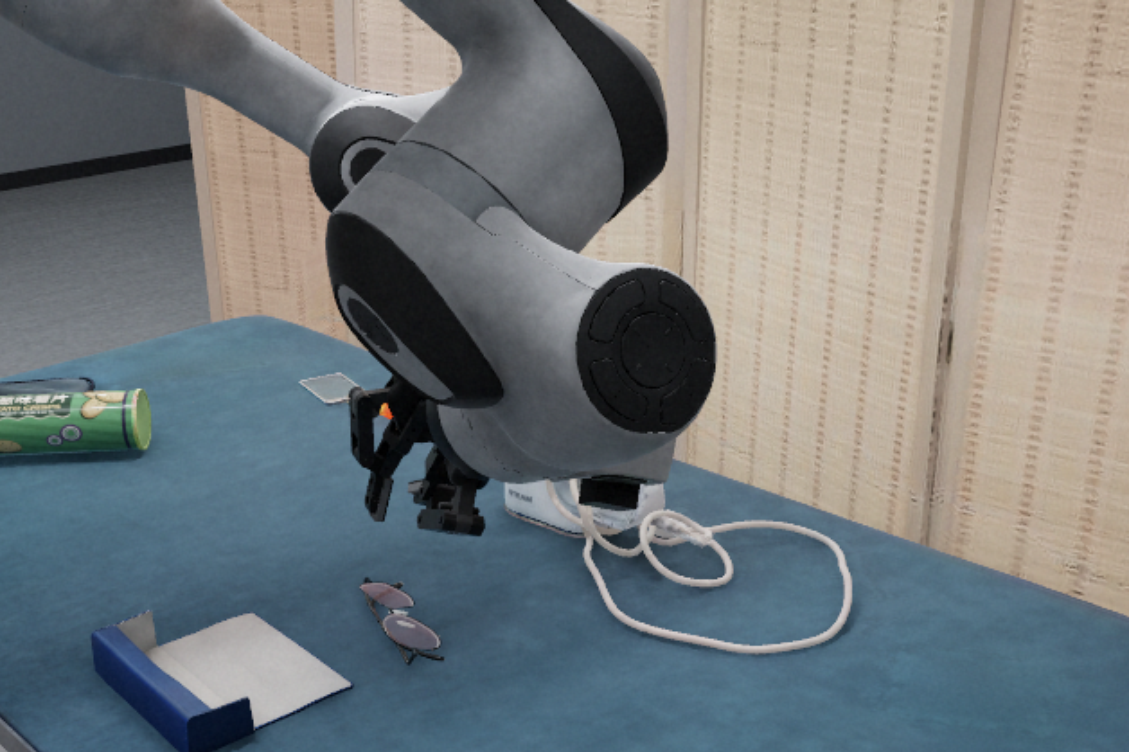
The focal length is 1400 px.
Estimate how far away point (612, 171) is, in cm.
62.9
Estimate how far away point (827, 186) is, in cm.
156.6
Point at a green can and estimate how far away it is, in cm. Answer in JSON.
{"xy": [6, 416], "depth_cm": 147.2}
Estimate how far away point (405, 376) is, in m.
0.644
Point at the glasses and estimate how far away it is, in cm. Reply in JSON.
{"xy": [408, 635], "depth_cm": 109.3}
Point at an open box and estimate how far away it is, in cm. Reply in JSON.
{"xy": [248, 682], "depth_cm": 105.8}
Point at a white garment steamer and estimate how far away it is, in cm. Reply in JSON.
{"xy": [586, 515], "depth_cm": 117.8}
